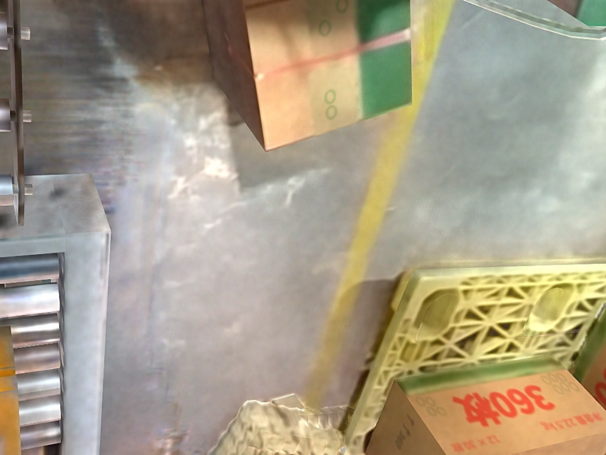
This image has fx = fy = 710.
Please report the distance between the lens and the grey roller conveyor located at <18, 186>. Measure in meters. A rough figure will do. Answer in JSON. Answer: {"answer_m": 0.60}
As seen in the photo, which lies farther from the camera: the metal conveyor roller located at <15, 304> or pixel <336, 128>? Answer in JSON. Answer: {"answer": "pixel <336, 128>"}
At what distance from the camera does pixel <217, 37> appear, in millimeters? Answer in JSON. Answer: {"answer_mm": 1280}
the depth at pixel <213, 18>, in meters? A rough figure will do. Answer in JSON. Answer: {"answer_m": 1.26}
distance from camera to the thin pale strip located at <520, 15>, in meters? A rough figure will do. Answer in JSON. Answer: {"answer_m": 0.63}
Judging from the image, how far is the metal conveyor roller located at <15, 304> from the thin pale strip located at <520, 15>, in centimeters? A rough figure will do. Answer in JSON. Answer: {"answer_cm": 53}
